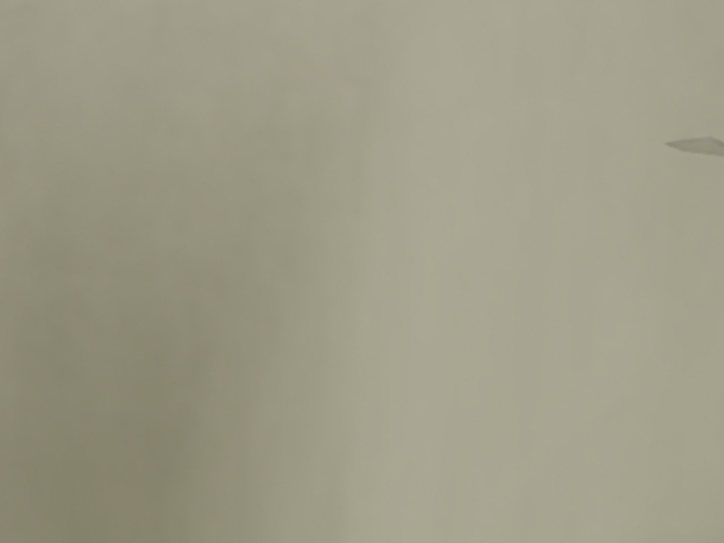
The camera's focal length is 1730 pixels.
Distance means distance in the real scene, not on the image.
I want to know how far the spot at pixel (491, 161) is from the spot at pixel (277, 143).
~0.013 metres

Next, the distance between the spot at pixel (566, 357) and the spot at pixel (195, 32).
~0.033 metres

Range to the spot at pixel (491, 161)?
~0.102 metres

